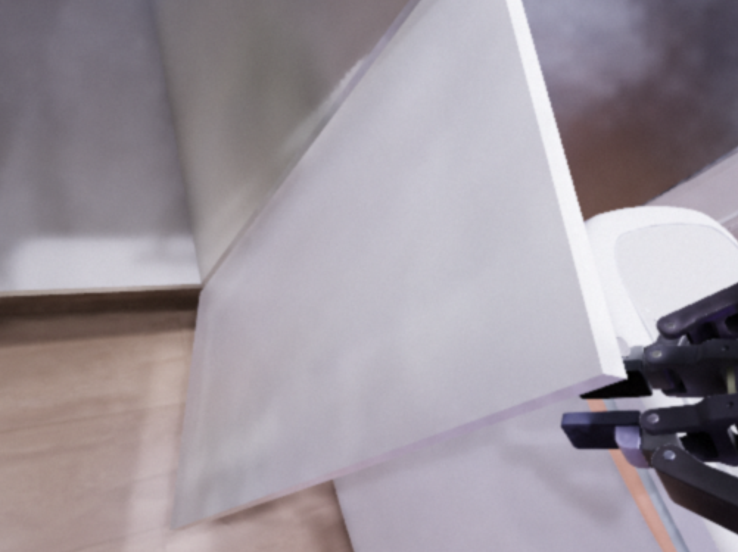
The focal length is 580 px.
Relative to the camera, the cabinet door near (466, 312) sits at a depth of 0.28 metres.
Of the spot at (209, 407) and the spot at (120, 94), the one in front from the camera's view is the spot at (209, 407).
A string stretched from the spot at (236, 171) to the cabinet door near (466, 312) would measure 0.47 metres.
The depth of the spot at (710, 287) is 0.56 metres.
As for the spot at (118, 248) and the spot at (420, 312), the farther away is the spot at (118, 248).
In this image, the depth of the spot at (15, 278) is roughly 0.66 metres.
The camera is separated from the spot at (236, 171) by 0.67 metres.
